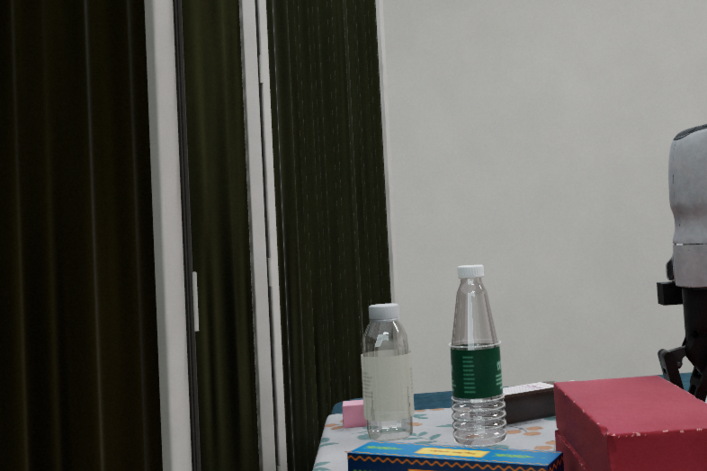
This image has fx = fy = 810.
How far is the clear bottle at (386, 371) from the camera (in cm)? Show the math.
True size ≈ 6.5 cm
Edge pixels: (361, 373), (411, 371)
Apparent size = √((411 - 361)² + (373 - 371)²) = 50 px
Distance = focal length · true size / apparent size = 810 · 6.5 / 50 = 105.3 cm
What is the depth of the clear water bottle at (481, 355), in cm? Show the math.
True size ≈ 6.1 cm
Edge pixels: (450, 357), (499, 355)
Apparent size = √((499 - 450)² + (357 - 355)²) = 49 px
Distance = focal length · true size / apparent size = 810 · 6.1 / 49 = 100.8 cm
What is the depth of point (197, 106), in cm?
121.1
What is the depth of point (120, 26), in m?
0.56
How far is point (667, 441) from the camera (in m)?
0.63
